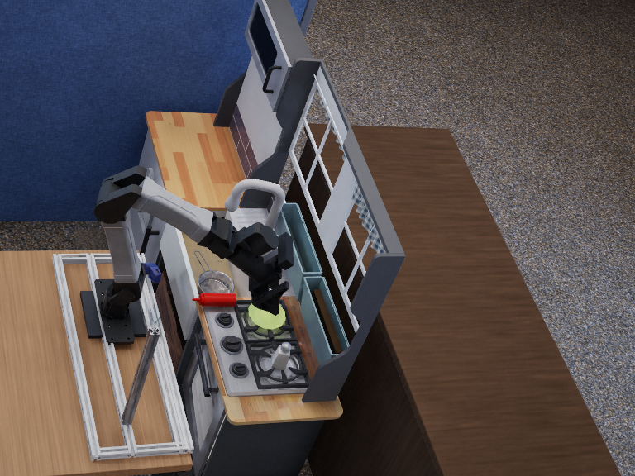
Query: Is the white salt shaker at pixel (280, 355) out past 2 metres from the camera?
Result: yes
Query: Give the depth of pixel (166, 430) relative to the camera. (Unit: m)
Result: approx. 2.86 metres
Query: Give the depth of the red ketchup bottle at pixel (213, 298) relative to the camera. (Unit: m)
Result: approx. 3.13 metres
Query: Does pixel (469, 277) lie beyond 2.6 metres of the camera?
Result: yes
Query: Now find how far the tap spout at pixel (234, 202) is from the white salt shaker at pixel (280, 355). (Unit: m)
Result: approx. 0.44 metres
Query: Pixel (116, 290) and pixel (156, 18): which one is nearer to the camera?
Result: pixel (116, 290)
